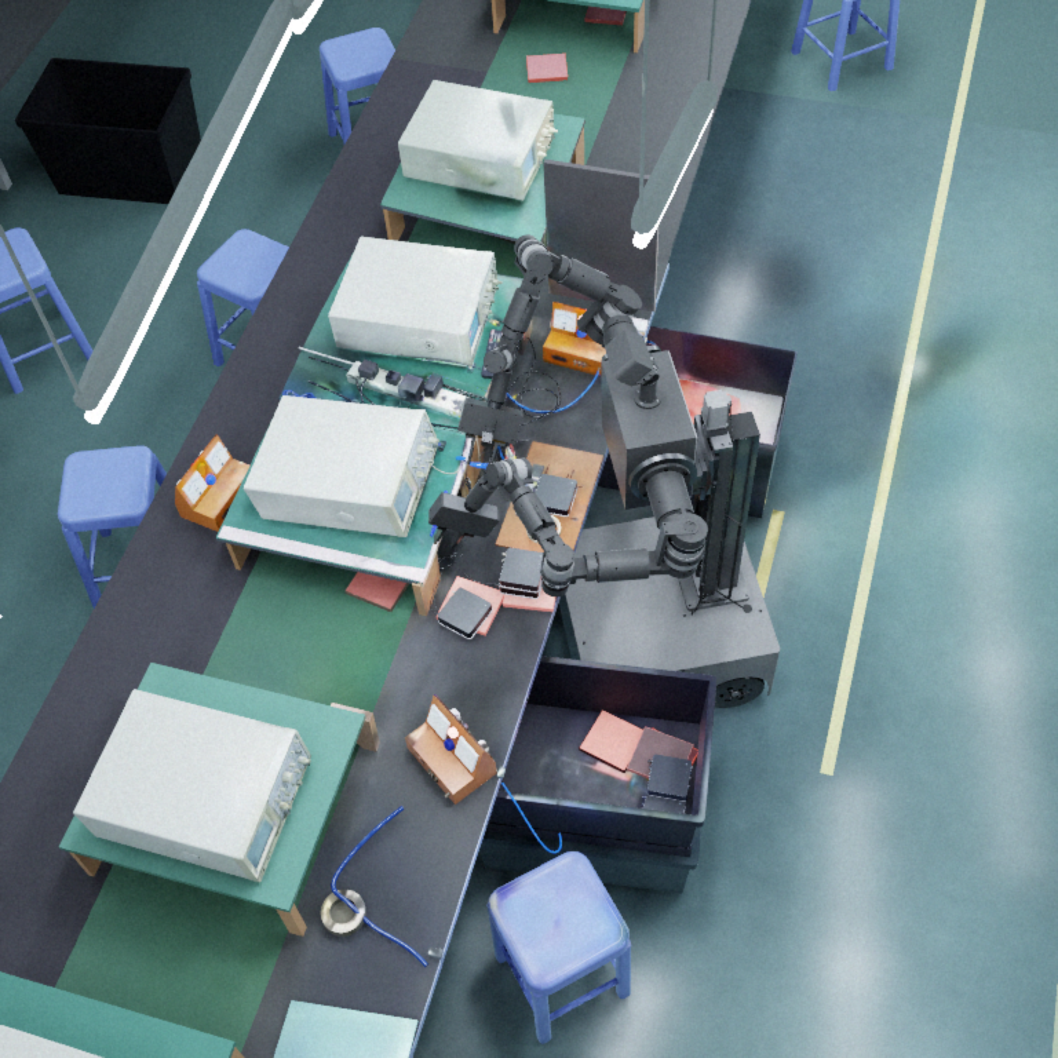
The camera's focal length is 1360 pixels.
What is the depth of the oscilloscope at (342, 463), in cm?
354.4
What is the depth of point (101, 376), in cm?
179.3
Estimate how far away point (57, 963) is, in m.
3.133
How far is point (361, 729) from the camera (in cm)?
331.5
